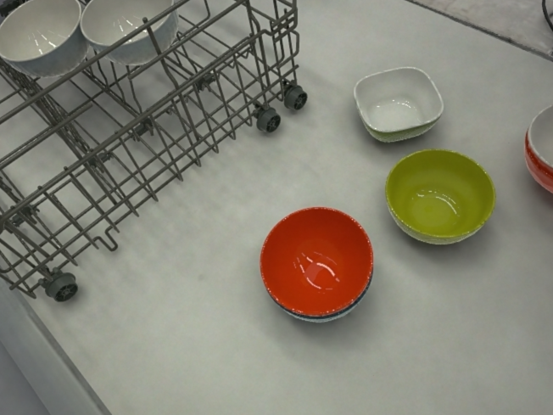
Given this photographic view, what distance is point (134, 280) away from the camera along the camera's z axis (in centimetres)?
57.3

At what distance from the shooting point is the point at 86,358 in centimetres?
53.2

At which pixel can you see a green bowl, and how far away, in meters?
[416,190], 0.569 meters

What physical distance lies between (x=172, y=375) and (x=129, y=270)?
0.14 metres

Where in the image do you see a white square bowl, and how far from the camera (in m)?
[409, 92], 0.641 m

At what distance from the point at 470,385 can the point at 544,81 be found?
418 millimetres

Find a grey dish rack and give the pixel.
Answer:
(55,288)

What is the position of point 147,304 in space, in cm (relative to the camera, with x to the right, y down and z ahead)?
(-14.8, 11.0, 55.5)

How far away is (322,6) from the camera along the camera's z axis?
30.94 inches

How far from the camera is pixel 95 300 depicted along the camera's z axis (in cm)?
56.7

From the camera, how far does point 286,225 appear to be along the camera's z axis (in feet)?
1.68

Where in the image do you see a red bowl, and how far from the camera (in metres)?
[315,275], 0.526 metres

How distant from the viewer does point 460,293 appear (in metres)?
0.51

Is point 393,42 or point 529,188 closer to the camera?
point 529,188

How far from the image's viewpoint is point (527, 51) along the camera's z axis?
0.67m

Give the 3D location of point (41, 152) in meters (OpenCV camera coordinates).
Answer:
(-0.344, -0.081, 0.704)

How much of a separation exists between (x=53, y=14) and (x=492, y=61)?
0.61 meters

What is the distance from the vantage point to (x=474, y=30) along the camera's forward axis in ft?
2.32

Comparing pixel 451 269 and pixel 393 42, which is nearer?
pixel 451 269

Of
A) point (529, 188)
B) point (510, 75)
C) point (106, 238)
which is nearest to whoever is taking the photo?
point (529, 188)

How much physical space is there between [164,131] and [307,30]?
30.0 cm

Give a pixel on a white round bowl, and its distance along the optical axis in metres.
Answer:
(30, 34), 0.647 metres
